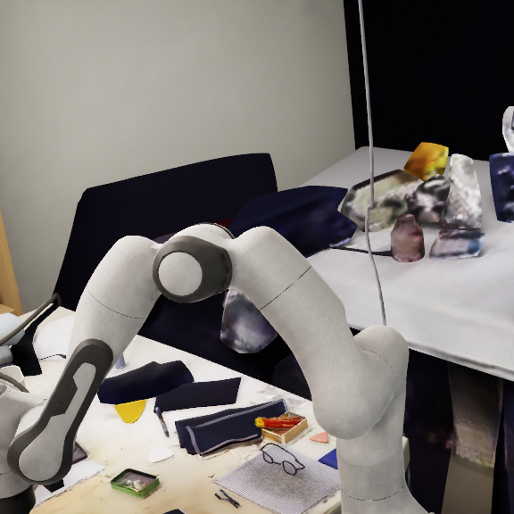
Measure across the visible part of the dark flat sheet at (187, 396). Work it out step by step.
True size ~ 19.4 cm
Opposite edges: (155, 401), (238, 389)
Apparent size = sqrt((238 - 155)**2 + (401 - 389)**2) = 84 px
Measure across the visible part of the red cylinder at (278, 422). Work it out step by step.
True size ~ 9.1 cm
Opposite edges: (255, 421), (297, 424)
Apparent size = sqrt((297 - 255)**2 + (424 - 421)**2) = 42 px
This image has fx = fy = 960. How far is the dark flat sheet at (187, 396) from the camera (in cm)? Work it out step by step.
Distance = focal length * true size / apparent size = 960 * 19.4 / 84 = 221.7 cm
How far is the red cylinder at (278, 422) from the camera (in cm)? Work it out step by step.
Distance = focal length * true size / apparent size = 960 * 9.1 / 42 = 208.0 cm
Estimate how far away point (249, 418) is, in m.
2.116
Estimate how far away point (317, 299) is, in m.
1.484
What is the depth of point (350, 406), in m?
1.422
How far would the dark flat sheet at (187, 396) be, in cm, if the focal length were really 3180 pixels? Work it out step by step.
Distance = focal length * true size / apparent size = 3180 * 19.4 / 84 = 734.4 cm
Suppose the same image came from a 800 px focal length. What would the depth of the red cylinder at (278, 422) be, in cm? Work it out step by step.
Distance = focal length * true size / apparent size = 800 * 9.1 / 42 = 173.3 cm
